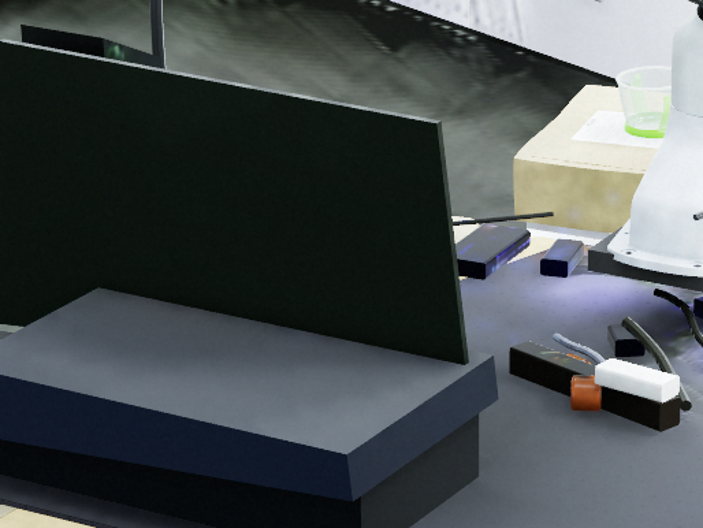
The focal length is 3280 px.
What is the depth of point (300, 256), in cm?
313.7
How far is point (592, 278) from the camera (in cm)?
364.2
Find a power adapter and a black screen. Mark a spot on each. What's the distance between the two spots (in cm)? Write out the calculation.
Power adapter: pixel (610, 372), depth ≈ 325.3 cm
Black screen: pixel (285, 223), depth ≈ 313.3 cm
Offset in the image plane ≈ 34.8 cm
Depth offset = 325.3 − 313.3 = 12.0 cm
Straight-line distance = √(offset in the image plane² + depth offset²) = √(34.8² + 12.0²) = 36.8 cm
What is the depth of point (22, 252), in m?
3.308
